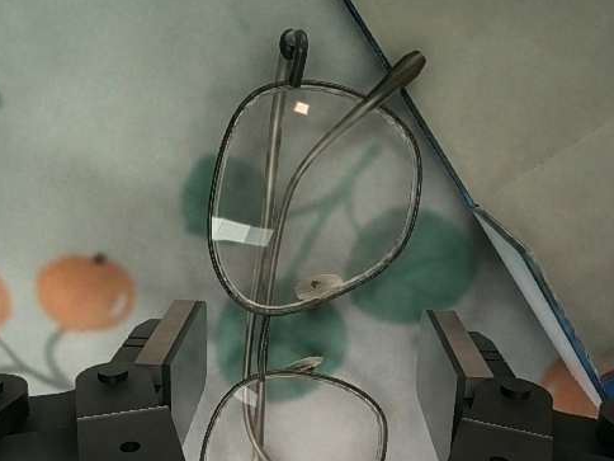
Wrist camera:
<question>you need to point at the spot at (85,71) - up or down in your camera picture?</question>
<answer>up</answer>
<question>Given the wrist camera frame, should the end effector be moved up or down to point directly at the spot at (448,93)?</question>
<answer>up</answer>
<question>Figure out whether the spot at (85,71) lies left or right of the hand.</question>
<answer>left</answer>
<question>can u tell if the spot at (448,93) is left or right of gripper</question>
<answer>right</answer>
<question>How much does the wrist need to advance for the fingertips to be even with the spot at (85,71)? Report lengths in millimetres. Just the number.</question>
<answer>16</answer>
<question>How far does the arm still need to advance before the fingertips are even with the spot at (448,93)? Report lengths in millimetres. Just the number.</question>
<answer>15</answer>
